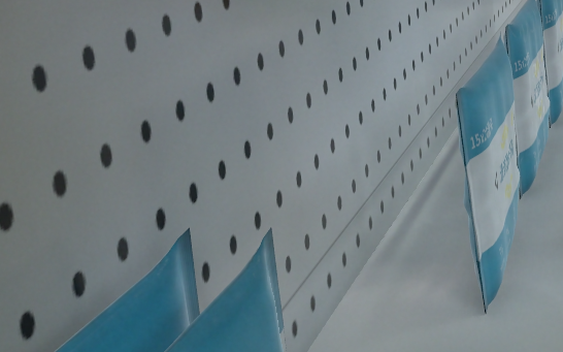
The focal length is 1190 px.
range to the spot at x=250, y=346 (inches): 10.0
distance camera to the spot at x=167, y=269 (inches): 11.0
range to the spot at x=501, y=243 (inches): 18.2
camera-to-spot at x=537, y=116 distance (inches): 24.0
